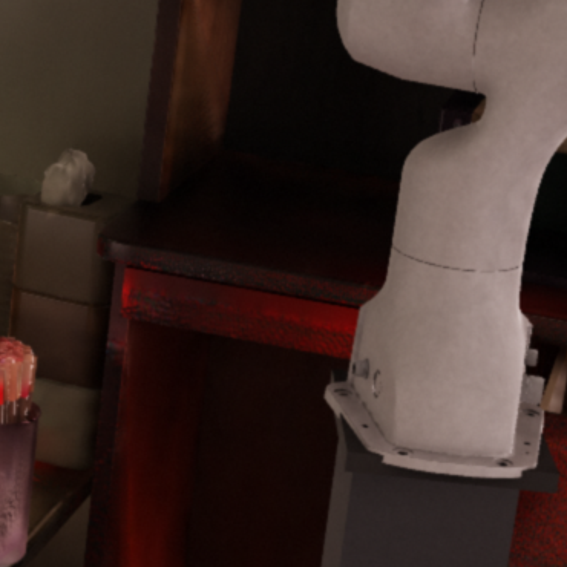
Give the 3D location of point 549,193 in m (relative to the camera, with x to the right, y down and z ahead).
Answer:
(0.299, -0.101, 2.544)

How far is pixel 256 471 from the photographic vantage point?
2.88 metres

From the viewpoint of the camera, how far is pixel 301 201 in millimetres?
2598

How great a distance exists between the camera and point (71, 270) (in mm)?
2504

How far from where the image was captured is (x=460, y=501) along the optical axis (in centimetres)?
188.1

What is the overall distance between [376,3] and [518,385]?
328mm

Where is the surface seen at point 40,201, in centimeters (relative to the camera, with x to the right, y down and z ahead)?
(-27.3, -9.2, 251.7)

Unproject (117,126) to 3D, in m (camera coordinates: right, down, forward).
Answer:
(-0.241, -0.228, 3.250)

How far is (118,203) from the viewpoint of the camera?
255.2 cm

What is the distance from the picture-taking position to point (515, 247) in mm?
1855

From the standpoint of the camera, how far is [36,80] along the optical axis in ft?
10.59

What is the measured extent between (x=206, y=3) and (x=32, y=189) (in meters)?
0.47

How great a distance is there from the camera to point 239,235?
7.954ft

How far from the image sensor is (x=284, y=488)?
9.440 ft
